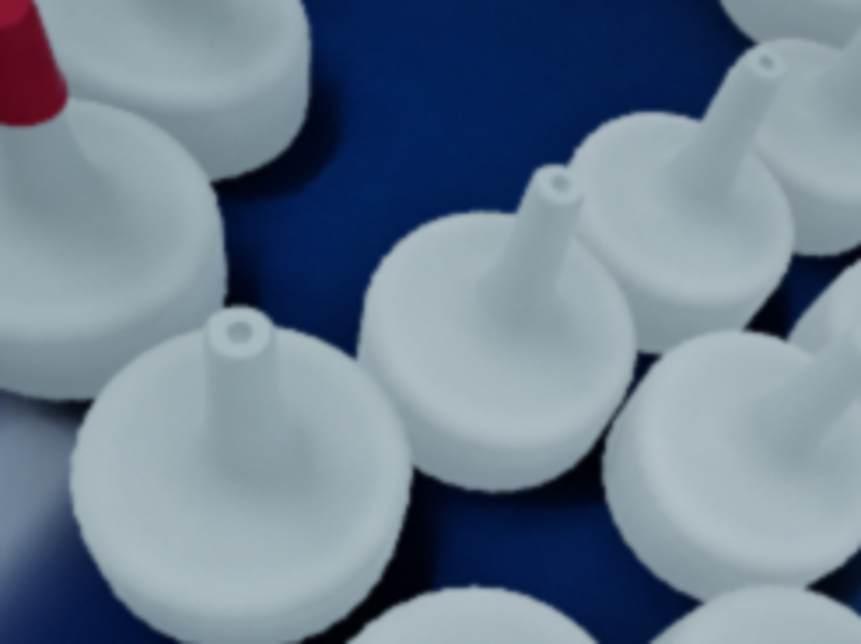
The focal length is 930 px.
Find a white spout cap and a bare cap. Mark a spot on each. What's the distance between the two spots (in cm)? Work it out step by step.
White spout cap: pixel (264, 505), depth ≈ 8.9 cm
Bare cap: pixel (729, 470), depth ≈ 10.6 cm
Offset across the image ≈ 4.8 cm
Depth offset = 10.6 - 8.9 = 1.7 cm
Straight-line distance = sqrt(offset across the image^2 + depth offset^2) = sqrt(4.8^2 + 1.7^2) = 5.1 cm
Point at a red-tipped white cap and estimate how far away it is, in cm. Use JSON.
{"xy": [1, 257], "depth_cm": 9.4}
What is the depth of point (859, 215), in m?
0.137
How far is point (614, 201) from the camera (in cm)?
12.0
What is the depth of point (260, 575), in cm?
8.8
